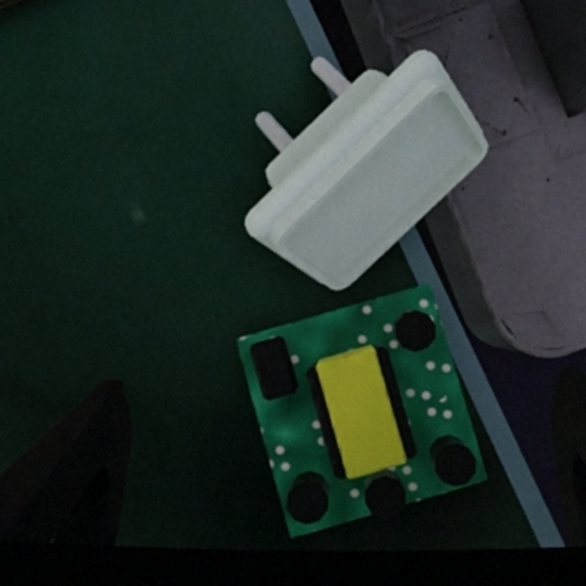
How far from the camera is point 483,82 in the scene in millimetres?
670

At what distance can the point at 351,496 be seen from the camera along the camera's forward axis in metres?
0.180

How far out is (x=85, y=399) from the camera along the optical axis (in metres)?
0.136

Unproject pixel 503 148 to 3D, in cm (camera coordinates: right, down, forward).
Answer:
(18.3, -12.6, 67.1)

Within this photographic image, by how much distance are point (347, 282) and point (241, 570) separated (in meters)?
0.155

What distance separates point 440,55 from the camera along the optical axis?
676 millimetres

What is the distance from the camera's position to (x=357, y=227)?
0.167 meters

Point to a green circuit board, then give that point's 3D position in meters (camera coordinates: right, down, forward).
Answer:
(394, 443), at (0.021, 0.031, 0.166)

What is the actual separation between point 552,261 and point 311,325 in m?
0.529

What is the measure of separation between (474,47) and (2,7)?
1.814 feet

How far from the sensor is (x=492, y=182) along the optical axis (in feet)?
2.197

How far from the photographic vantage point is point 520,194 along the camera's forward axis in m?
0.666

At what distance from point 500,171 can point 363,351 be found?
1.779ft

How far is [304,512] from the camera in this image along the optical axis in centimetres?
16.9

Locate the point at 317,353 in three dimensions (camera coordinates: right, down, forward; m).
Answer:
(0.006, 0.013, 0.181)
